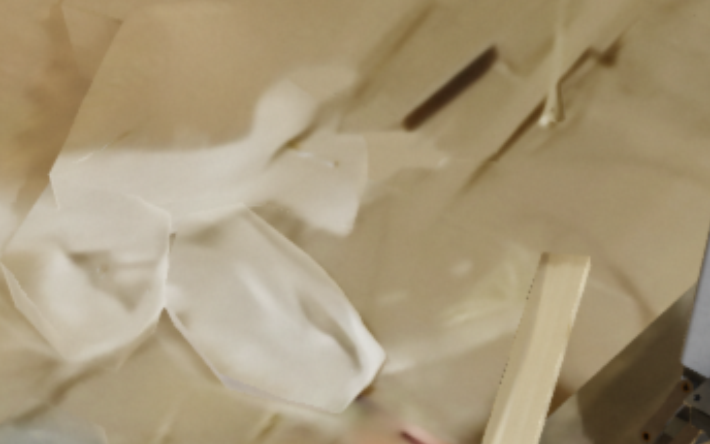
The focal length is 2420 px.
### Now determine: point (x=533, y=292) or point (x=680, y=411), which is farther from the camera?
point (x=533, y=292)

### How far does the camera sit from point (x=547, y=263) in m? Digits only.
1.63

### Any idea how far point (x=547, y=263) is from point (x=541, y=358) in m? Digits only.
0.09

